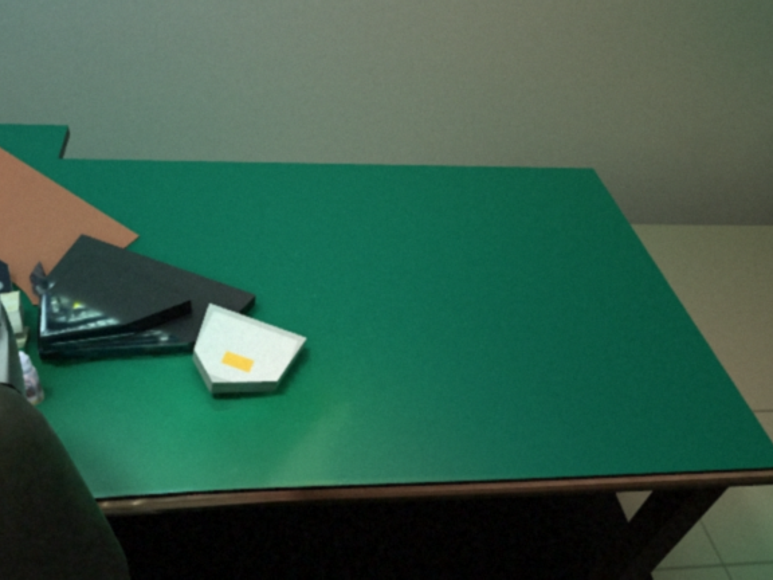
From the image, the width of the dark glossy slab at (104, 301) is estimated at 14.0 centimeters.
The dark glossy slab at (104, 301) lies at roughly 83.3 centimeters from the camera.
